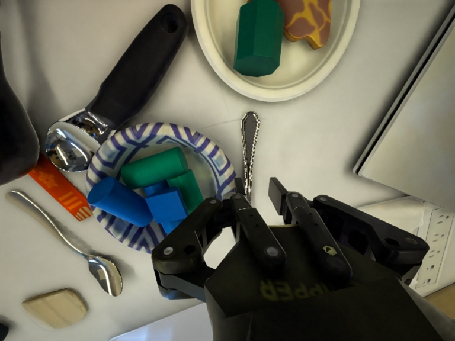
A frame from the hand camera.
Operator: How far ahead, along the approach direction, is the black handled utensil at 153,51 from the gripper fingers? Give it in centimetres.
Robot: 1.4 cm.
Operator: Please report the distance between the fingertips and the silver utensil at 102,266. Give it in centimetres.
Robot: Distance is 24.0 cm.
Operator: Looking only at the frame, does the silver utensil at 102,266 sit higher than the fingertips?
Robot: No.
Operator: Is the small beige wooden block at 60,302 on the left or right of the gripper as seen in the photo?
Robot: Easy: left.
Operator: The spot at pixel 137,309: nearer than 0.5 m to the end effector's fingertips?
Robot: yes
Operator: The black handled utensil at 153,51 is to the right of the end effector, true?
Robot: no
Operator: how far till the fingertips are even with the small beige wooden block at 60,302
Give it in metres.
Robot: 0.011 m along the approach axis.
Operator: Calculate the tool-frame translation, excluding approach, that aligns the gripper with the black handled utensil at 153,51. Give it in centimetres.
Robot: It's 9.0 cm to the left and 11.9 cm up in the gripper's frame.
